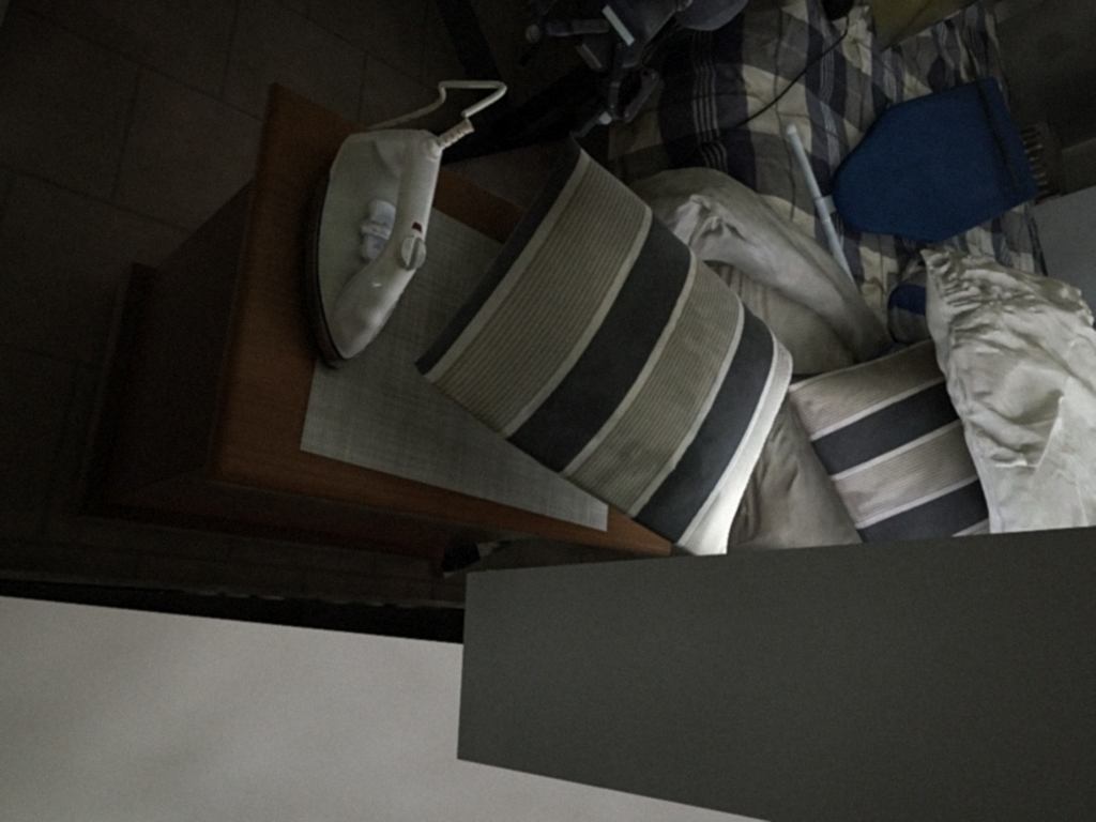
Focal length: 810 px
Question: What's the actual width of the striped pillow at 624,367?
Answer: Around 390 mm

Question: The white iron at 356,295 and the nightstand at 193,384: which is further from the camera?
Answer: The nightstand

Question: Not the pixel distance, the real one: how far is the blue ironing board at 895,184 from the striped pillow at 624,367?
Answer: Around 1237 mm

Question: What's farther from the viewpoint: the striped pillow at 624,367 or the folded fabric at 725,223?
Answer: The folded fabric

